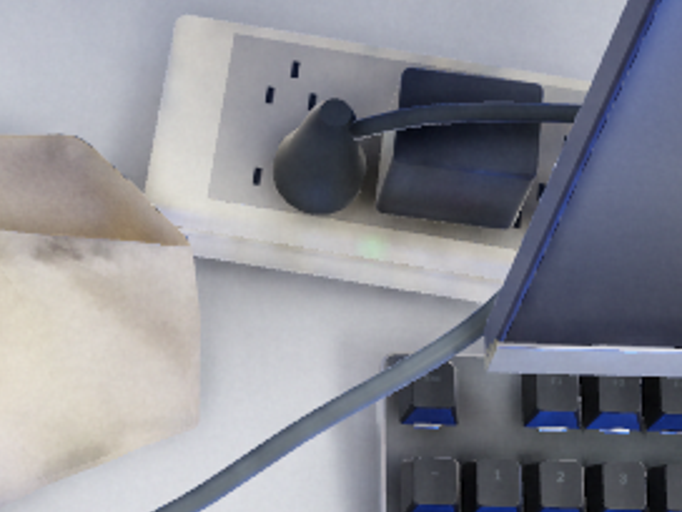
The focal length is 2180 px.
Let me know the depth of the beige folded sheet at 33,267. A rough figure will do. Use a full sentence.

Relative to the camera, the beige folded sheet at 33,267 sits at a depth of 0.68 m.

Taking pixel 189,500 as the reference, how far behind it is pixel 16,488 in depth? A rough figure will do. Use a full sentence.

Along the viewing axis, pixel 16,488 lies beyond pixel 189,500 by 0.10 m.

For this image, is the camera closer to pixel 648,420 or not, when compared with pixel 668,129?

no

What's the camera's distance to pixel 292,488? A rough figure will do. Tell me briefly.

Pixel 292,488 has a depth from the camera of 0.69 m.

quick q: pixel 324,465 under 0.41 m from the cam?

no

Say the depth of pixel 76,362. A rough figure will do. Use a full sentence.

From the viewpoint of this photo, pixel 76,362 is 0.69 m away.

